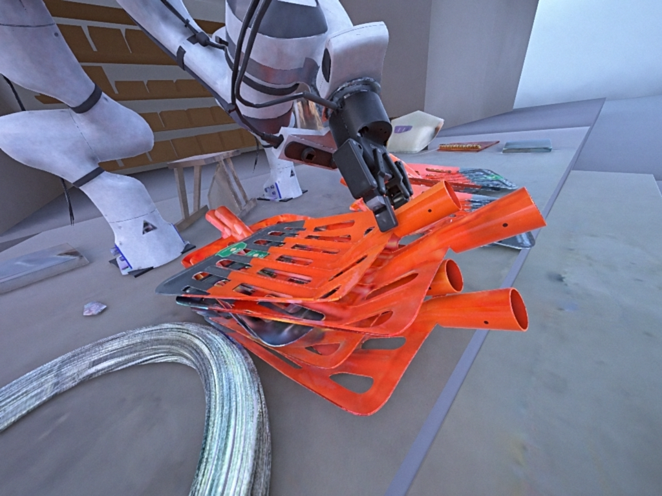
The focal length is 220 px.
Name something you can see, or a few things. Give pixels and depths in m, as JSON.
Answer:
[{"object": "small wooden stool", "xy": [220, 178], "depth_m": 0.776}, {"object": "pale blue-grey ribbed slab", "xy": [42, 263], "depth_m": 0.665}]

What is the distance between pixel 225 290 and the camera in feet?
1.122

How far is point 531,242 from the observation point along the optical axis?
47.3 centimetres

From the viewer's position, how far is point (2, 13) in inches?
12.90

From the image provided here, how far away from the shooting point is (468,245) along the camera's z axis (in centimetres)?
21.7

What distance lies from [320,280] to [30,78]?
24.39 inches

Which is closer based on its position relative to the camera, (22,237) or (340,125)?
(340,125)

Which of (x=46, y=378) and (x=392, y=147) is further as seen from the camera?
(x=392, y=147)

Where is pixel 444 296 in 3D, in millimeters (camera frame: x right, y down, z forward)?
(128, 55, 246)

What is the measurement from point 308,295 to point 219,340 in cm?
13.6

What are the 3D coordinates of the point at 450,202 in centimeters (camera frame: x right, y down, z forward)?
(12.1, -4.6, 22.1)

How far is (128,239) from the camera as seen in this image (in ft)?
1.882

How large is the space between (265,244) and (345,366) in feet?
1.072

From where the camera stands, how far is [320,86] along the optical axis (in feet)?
0.881

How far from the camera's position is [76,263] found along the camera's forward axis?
26.56 inches

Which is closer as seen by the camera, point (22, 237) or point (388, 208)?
point (388, 208)

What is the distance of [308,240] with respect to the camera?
466mm

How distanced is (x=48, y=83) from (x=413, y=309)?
0.711 m
